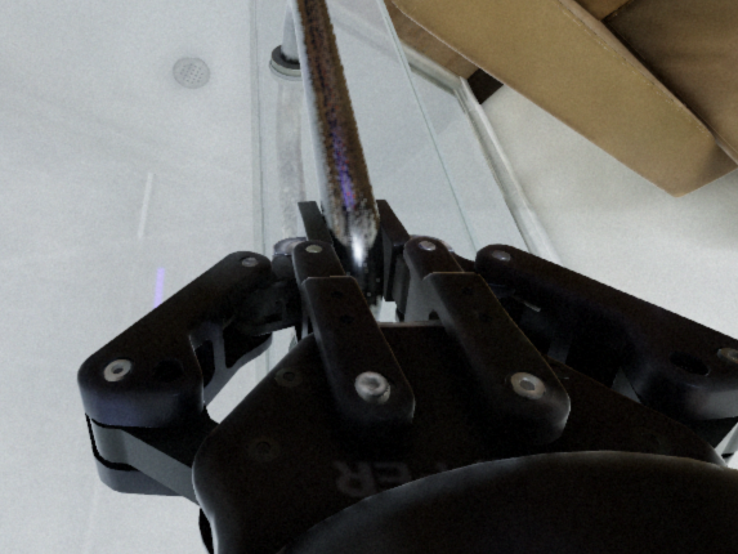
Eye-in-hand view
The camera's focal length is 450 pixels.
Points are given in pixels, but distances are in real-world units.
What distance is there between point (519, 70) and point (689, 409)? about 60.8 centimeters
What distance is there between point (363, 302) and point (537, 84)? about 64.4 centimeters
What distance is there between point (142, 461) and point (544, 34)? about 64.7 centimeters
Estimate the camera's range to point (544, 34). about 57.9 centimeters
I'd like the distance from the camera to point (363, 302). about 9.8 centimeters
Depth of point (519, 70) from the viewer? about 61.7 centimeters
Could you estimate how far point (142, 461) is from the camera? about 7.9 centimeters
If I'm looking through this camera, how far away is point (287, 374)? about 8.7 centimeters
